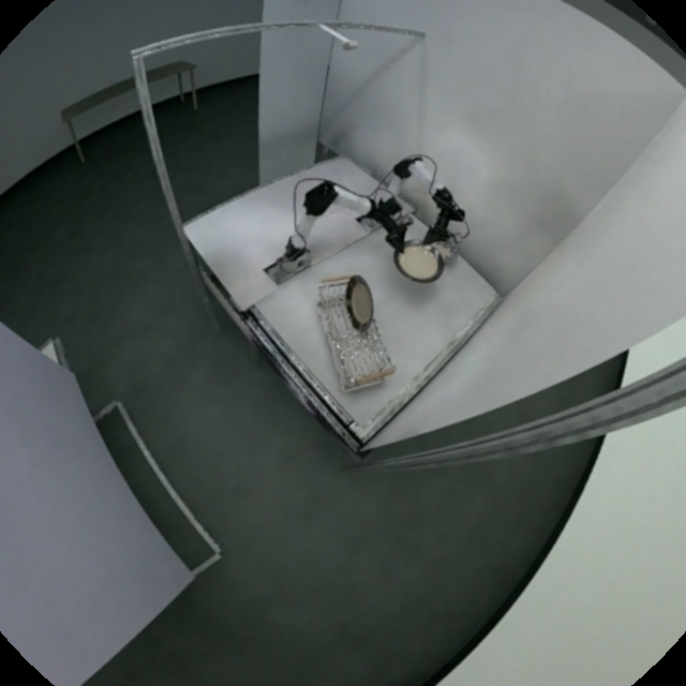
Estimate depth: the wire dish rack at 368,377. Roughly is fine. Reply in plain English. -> The z-distance from the camera to the wire dish rack at 368,377 is 1.1 metres.
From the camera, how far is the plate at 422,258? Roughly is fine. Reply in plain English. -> The plate at 422,258 appears at a camera distance of 1.3 metres.
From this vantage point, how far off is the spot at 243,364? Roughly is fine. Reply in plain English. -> Measured from the camera, the spot at 243,364 is 2.0 metres away.
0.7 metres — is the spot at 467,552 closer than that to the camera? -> No
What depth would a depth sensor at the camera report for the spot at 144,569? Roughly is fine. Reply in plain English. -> The z-distance from the camera to the spot at 144,569 is 0.6 metres.
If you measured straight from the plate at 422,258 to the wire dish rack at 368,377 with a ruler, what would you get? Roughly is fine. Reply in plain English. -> The direct distance between the plate at 422,258 and the wire dish rack at 368,377 works out to 0.6 metres.
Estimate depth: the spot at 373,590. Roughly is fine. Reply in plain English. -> The range from the camera to the spot at 373,590 is 1.5 metres.
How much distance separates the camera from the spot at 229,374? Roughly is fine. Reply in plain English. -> Seen from the camera, the spot at 229,374 lies at a depth of 1.9 metres.
